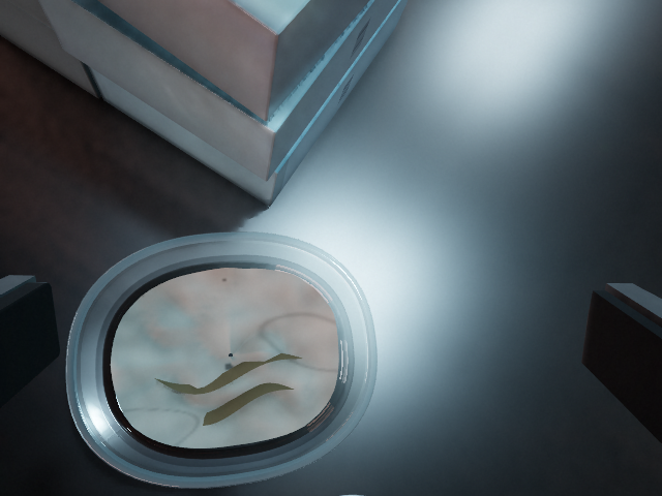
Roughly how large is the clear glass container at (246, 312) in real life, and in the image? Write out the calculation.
Physical size ≈ 16.2 cm
Opposite edges: (65, 373), (376, 345)
Size in the image = sqrt((376 - 65)^2 + (373 - 345)^2) = 312 px
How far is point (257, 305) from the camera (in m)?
0.321
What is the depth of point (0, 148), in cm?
33.3
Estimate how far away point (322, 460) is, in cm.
32.2
